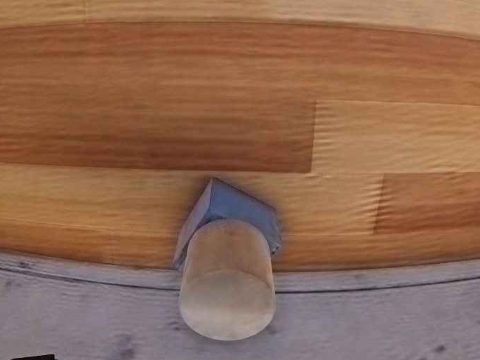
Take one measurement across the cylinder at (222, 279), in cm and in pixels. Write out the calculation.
Physical size ≈ 2.7 cm
Edge pixels: (182, 279), (272, 279)
Apparent size = 272 − 182 = 90 px
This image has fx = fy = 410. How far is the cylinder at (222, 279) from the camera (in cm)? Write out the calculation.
Depth = focal length × physical size / apparent size = 410 × 2.7 / 90 = 12.3 cm
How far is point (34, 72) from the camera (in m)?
0.151
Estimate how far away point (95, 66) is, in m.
0.151
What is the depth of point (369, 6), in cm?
14.3
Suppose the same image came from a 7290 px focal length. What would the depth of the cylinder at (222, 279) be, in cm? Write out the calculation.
Depth = focal length × physical size / apparent size = 7290 × 2.7 / 90 = 218.7 cm
